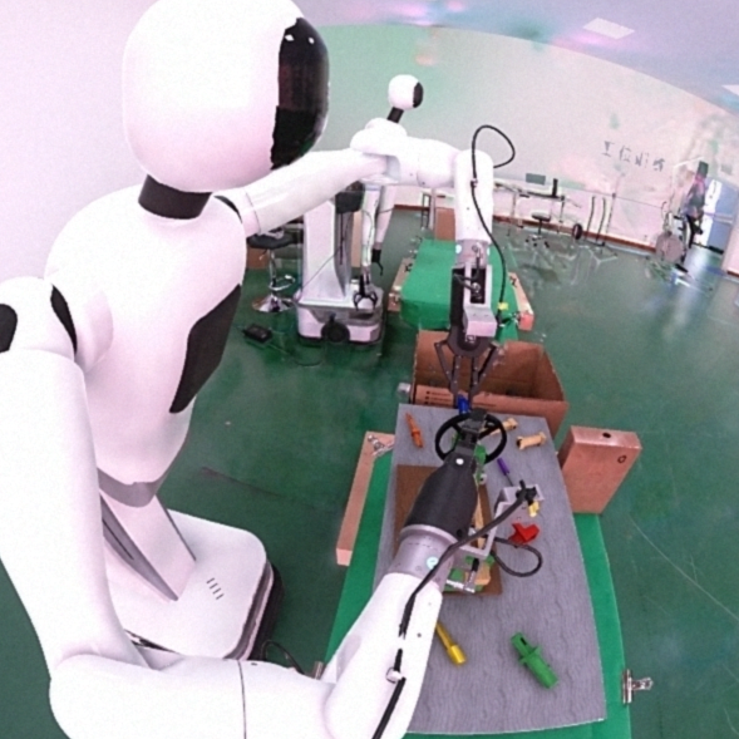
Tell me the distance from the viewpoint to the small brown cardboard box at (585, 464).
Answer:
0.752 meters.
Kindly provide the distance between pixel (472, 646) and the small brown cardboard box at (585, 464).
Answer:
0.483 meters.
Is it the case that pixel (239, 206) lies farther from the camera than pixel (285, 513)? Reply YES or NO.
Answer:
NO.
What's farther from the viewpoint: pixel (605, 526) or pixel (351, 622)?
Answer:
Pixel (605, 526).
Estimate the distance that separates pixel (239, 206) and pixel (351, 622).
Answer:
0.769 meters.
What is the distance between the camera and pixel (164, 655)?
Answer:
0.227 meters.
